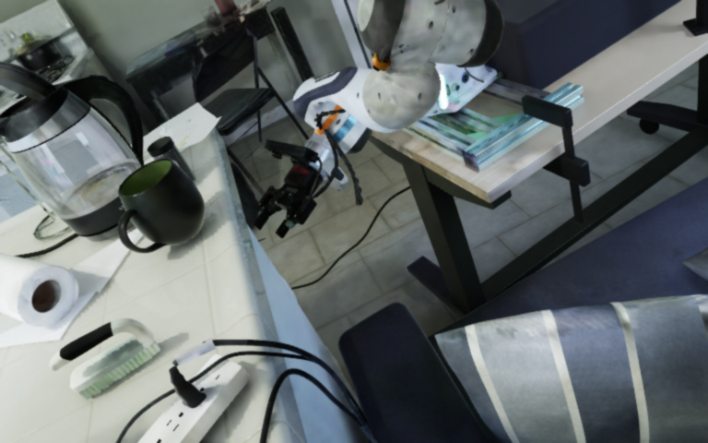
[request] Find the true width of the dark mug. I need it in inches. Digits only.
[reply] 4.4
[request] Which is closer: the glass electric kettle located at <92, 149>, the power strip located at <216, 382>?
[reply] power strip
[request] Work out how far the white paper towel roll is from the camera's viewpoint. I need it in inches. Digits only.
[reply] 27.7
